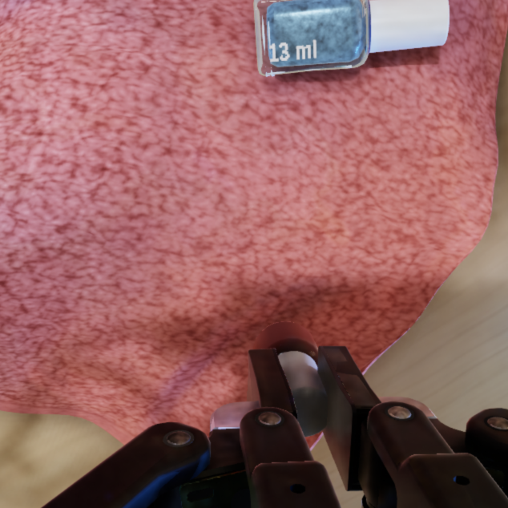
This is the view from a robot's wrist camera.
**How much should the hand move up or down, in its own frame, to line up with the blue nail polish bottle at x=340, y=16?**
10.0 cm up

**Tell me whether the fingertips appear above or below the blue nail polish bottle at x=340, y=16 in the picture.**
below

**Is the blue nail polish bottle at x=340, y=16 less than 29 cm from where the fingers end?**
yep

